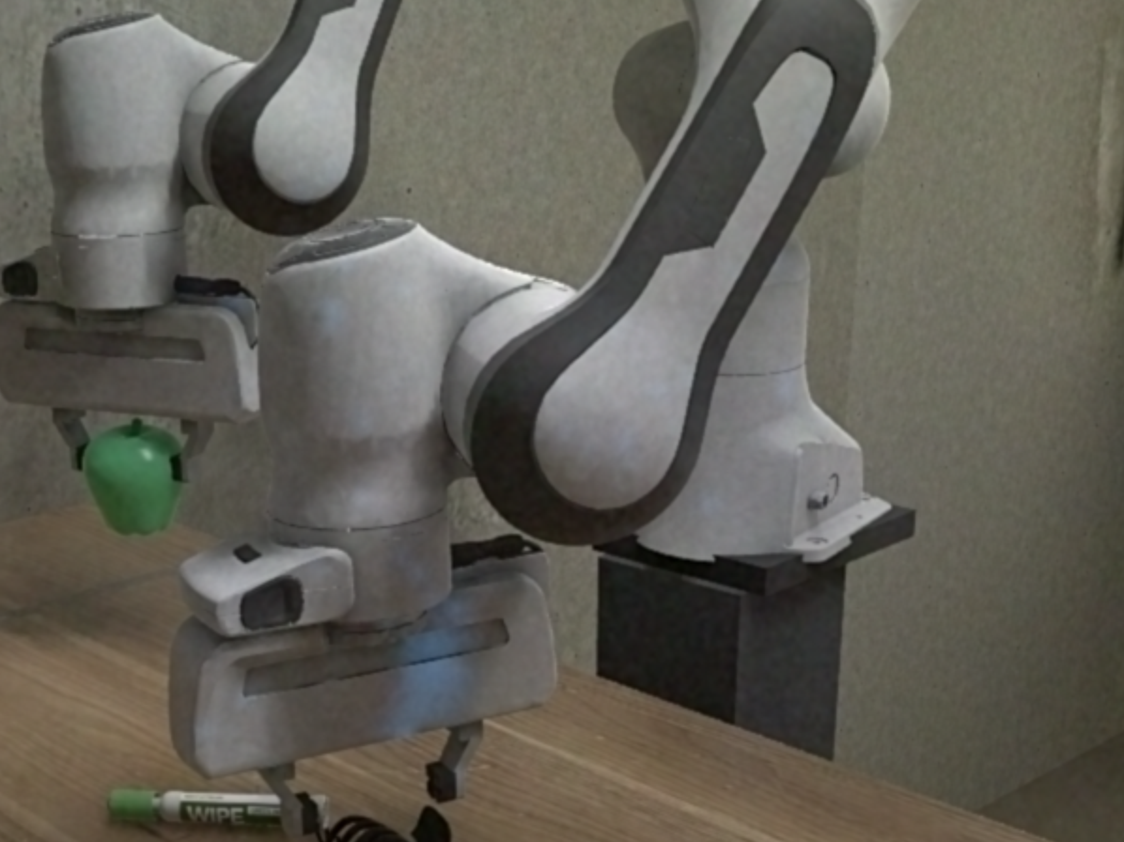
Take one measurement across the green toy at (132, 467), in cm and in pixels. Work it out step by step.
Actual size ≈ 7.5 cm
Endpoints: (130, 424), (136, 533)
Size in pixels = √((136 − 130)² + (533 − 424)²) = 109 px
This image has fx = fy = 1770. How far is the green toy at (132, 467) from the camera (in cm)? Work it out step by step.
Distance from the camera = focal length × actual size ÷ size in pixels = 1770 × 7.5 ÷ 109 = 121.8 cm
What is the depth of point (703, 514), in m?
1.350
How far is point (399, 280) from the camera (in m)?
0.793
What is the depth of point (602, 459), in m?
0.735
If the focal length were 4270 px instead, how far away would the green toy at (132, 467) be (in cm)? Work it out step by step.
Distance from the camera = focal length × actual size ÷ size in pixels = 4270 × 7.5 ÷ 109 = 293.8 cm
